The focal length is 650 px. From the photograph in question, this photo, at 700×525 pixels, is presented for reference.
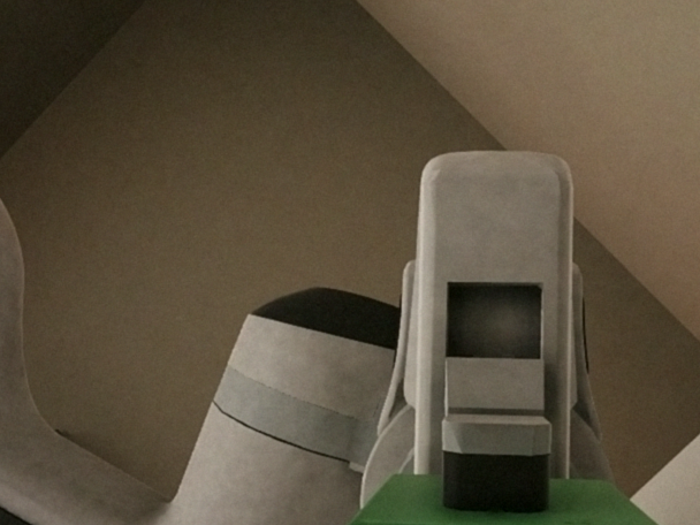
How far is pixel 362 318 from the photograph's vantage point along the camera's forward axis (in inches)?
11.57

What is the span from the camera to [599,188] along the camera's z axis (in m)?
1.692

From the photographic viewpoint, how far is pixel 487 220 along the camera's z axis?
0.494ft

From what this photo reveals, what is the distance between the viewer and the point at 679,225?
1372 mm

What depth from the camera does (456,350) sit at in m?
0.154

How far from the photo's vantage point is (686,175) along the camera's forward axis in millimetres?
1143

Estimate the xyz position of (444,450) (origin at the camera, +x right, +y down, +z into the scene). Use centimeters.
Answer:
(1.6, 3.1, 10.3)

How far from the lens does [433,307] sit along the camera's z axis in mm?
150

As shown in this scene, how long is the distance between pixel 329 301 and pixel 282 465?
7.5cm

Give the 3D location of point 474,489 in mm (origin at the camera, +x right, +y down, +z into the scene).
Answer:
(20, 36, 97)

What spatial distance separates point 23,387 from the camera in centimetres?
36.4

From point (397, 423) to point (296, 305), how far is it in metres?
0.097

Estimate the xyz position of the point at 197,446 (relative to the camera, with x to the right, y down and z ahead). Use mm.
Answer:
(-69, 87, 311)

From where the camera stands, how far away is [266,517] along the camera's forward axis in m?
0.275

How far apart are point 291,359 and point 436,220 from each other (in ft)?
0.485
